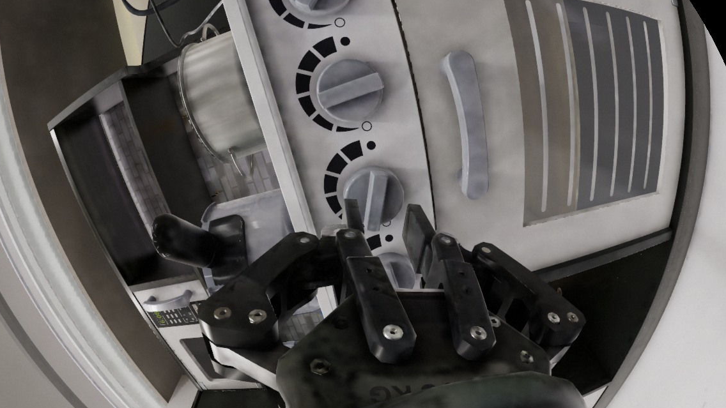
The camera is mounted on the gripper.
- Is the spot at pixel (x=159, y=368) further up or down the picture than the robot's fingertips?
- down
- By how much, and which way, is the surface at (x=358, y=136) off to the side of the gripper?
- left by 11 millimetres
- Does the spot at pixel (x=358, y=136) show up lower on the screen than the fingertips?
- no
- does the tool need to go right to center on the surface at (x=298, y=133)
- no
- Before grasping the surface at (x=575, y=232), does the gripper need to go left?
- no
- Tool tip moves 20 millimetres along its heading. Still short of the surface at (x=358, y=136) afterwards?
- yes
